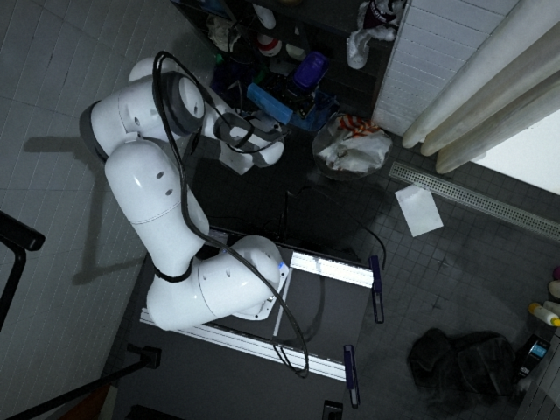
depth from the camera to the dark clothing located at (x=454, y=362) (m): 1.93
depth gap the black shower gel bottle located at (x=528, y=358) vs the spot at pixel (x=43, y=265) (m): 0.45
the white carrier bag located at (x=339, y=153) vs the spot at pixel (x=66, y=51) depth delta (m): 0.73
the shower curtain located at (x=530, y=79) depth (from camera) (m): 0.76
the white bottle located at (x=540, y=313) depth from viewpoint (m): 1.78
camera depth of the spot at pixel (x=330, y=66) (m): 1.62
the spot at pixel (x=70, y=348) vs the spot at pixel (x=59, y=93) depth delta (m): 0.63
